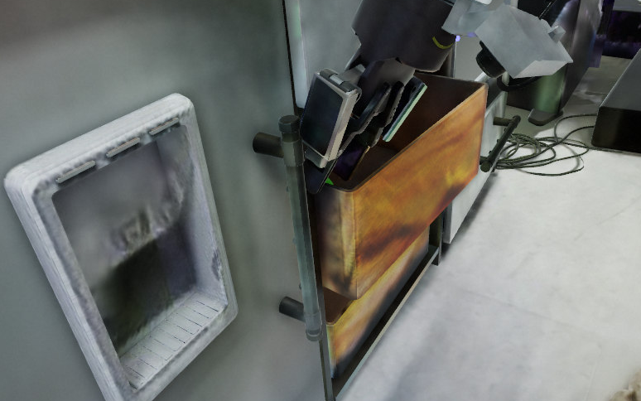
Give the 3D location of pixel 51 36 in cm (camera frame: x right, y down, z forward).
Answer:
(-11.9, -7.3, 21.6)

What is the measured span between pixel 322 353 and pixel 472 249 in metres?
0.427

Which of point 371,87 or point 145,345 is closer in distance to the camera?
point 145,345

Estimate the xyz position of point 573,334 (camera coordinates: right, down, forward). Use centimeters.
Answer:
(35.2, 18.6, 70.0)

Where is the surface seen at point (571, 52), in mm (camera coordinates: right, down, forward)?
(608, -358, 1208)

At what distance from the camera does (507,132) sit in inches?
34.12

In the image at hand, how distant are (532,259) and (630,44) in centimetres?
114.9

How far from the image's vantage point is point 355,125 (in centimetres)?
36.7

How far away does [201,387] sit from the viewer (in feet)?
1.219

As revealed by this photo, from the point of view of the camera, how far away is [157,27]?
26.2 cm

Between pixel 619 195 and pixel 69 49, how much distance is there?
1.027m

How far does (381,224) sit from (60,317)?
0.300 meters

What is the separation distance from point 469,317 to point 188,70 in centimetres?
59.6

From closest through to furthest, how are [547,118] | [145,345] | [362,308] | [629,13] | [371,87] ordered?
[145,345], [371,87], [362,308], [547,118], [629,13]

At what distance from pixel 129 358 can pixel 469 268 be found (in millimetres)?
630

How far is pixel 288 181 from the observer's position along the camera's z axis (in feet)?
1.163

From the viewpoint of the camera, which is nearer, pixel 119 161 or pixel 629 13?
pixel 119 161

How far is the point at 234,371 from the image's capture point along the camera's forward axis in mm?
404

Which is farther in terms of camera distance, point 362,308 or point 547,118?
point 547,118

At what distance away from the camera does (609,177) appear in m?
1.031

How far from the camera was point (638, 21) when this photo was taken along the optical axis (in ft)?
5.083

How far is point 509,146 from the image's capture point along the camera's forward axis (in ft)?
3.839

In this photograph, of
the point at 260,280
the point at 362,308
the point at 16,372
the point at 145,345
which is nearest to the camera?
the point at 16,372
